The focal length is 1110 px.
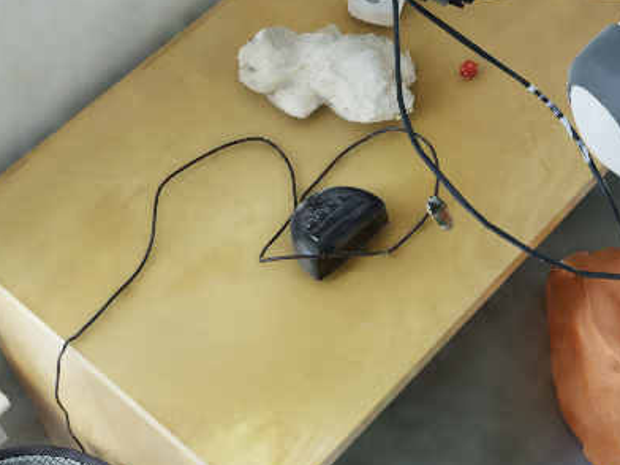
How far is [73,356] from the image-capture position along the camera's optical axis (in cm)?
107.9

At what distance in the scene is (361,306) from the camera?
1065 mm

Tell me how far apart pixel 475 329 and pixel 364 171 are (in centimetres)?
26.7

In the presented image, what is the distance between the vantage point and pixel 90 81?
125.9 centimetres

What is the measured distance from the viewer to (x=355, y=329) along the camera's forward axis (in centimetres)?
104.9

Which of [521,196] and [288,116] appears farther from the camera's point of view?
[288,116]

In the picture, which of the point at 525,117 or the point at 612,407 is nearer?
the point at 612,407

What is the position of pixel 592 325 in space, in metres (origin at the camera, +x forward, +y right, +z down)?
(1.142, 0.285, 0.094)

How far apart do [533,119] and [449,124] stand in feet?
0.287

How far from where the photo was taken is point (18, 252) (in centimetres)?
112.4

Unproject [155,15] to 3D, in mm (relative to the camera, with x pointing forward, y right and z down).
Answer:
(1292, -180, -255)

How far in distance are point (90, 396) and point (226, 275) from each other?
202mm

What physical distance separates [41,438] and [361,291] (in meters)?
0.705

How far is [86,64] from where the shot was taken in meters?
1.237

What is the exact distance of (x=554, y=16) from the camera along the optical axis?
128.0 cm

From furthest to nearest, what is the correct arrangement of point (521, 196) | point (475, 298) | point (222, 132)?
point (222, 132)
point (521, 196)
point (475, 298)

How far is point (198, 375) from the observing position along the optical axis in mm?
1028
